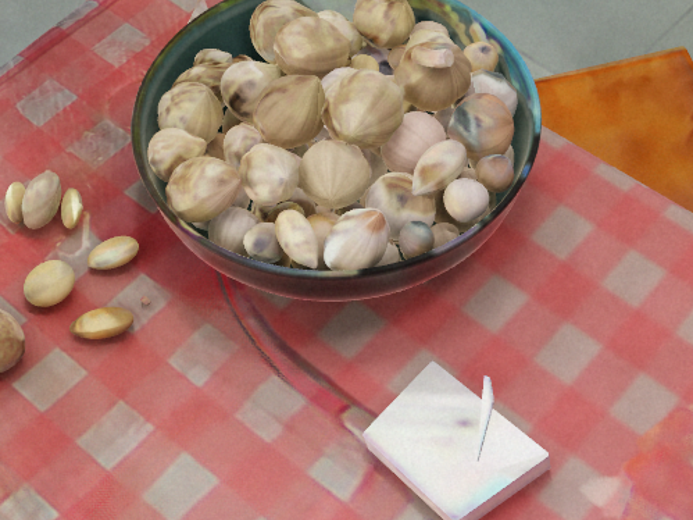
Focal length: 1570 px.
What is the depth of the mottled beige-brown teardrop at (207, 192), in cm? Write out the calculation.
Actual size ≈ 4.1 cm
Opposite edges: (179, 164), (224, 210)
Apparent size = √((224 - 179)² + (210 - 164)²) = 64 px
Depth = focal length · actual size / apparent size = 1570 · 4.1 / 64 = 100.6 cm
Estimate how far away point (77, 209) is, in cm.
103.2
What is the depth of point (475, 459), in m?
0.908
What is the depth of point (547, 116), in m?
1.520
